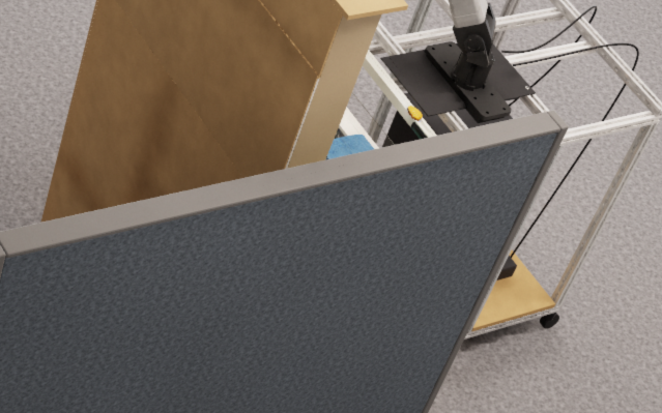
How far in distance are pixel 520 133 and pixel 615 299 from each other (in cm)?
121.2

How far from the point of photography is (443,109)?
11.240 feet

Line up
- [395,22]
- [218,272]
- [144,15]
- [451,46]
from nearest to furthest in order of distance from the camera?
1. [218,272]
2. [144,15]
3. [451,46]
4. [395,22]

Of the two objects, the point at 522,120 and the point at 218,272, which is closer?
the point at 218,272

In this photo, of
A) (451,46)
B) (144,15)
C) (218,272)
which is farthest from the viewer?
(451,46)

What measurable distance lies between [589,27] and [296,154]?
3.137 ft

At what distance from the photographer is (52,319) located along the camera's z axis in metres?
2.72

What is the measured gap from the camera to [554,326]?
4.06 meters

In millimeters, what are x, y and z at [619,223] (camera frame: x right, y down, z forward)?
(665, 38, 4375)

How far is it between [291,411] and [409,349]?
24.3cm

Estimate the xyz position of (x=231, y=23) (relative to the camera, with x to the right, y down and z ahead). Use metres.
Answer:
(-0.162, -0.299, 3.086)

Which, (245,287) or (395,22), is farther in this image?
(395,22)

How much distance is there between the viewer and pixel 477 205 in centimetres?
313.4

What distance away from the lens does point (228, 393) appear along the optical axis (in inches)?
123.67

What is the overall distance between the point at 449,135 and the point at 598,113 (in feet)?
5.66

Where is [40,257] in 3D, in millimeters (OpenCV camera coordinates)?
(-399, 70, 2597)

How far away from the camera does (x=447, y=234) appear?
315.0 centimetres

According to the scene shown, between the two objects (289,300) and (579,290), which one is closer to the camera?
(289,300)

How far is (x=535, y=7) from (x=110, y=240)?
8.106 feet

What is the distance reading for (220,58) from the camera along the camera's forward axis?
3137 millimetres

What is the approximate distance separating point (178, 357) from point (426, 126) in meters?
0.69

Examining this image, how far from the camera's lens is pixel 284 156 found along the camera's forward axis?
3.03 m

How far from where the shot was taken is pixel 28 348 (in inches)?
107.77
